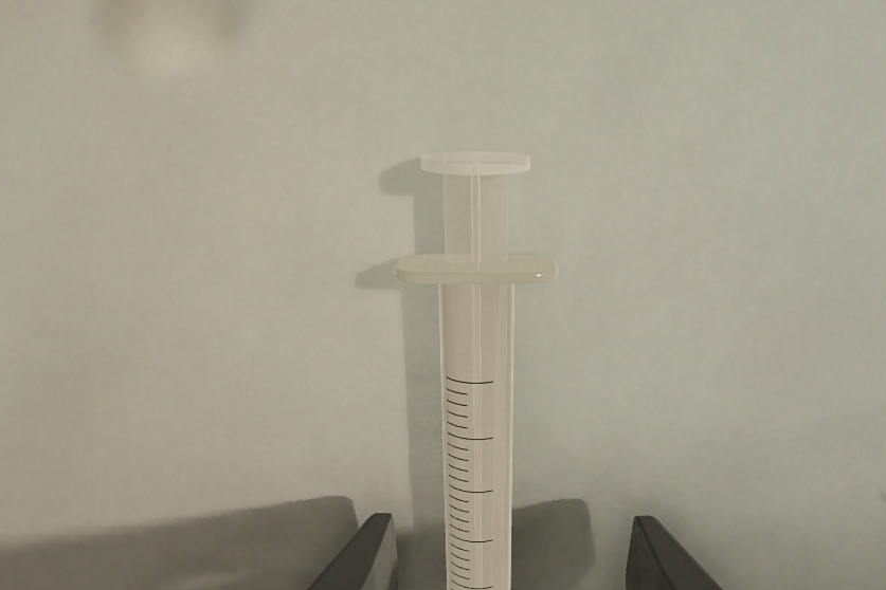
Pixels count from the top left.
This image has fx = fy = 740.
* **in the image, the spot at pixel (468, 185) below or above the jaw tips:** above
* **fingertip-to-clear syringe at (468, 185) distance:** 2 inches
